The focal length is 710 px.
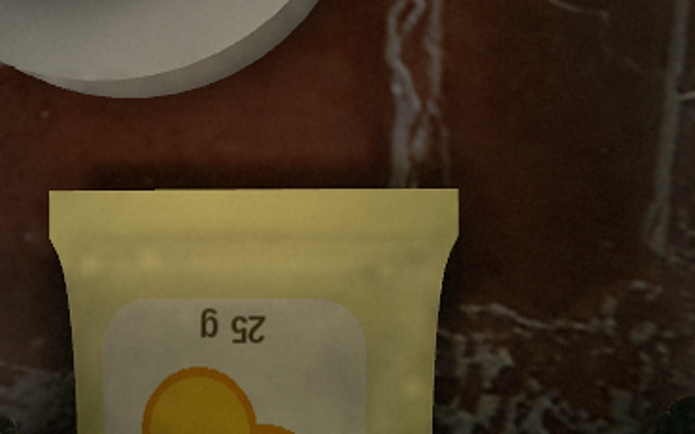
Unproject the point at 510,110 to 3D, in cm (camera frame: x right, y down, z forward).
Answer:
(2.5, -1.7, 11.1)

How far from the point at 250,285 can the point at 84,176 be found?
0.112 ft

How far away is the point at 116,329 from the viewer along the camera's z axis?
0.096 m

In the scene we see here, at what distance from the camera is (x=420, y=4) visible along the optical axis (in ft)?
0.361

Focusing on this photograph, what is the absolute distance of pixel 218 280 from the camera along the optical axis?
97 mm

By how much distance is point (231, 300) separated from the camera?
0.096 metres

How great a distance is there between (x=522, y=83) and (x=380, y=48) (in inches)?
0.89

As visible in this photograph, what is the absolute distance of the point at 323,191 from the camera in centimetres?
10.0

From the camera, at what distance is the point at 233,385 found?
9.5 centimetres

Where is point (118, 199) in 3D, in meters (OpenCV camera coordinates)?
(-0.033, -0.003, 0.099)

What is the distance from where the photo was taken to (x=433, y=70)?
0.361 ft

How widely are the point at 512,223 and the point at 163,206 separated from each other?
5.3cm

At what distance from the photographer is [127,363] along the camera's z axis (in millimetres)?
95

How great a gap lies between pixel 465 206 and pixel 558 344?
0.99 inches

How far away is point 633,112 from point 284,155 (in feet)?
0.178

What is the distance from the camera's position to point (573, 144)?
111mm

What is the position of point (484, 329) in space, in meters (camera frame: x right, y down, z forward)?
(0.021, 0.017, 0.111)

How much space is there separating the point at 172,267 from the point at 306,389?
2.5 cm
